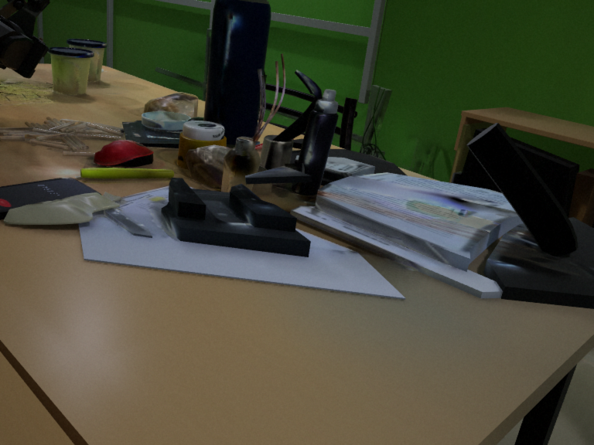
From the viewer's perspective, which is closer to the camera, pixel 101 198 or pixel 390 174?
pixel 101 198

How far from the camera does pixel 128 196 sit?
0.771 metres

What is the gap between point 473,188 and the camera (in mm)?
940

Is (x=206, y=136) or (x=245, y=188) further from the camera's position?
(x=206, y=136)

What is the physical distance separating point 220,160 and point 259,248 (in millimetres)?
249

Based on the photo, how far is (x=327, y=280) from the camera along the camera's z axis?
611mm

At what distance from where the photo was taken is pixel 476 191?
0.930 meters

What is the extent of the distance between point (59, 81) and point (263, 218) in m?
0.927

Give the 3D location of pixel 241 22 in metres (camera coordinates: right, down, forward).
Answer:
(-0.089, -0.321, 0.907)

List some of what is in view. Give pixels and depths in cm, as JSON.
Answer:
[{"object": "reed diffuser", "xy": [245, 162], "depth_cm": 80.9}, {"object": "black bottle", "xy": [317, 136], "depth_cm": 84.3}, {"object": "white paper", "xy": [354, 269], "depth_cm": 64.7}, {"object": "black block", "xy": [185, 211], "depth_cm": 66.5}]

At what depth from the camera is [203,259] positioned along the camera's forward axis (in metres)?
0.622

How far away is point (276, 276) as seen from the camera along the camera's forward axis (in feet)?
1.983

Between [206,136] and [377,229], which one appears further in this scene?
[206,136]

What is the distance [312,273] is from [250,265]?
69 mm

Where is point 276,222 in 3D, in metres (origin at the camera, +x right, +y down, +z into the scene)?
(-0.024, 0.000, 0.665)

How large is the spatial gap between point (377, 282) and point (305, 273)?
0.080 m

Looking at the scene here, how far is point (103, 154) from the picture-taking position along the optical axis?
88.6 centimetres

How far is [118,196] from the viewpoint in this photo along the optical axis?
0.757 m
